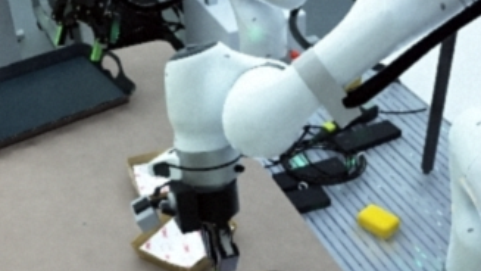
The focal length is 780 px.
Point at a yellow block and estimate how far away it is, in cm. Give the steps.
Pixel: (372, 214)
Opposite edges: (361, 212), (395, 231)
Span in pixels = sqrt((395 - 361)^2 + (231 - 212)^2) = 39 px
Actual span ≈ 7.6 cm
Depth = focal length * actual span / span in pixels = 780 * 7.6 / 39 = 152.0 cm
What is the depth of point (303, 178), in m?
1.651
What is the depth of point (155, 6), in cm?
164.8
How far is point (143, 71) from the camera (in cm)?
182.9
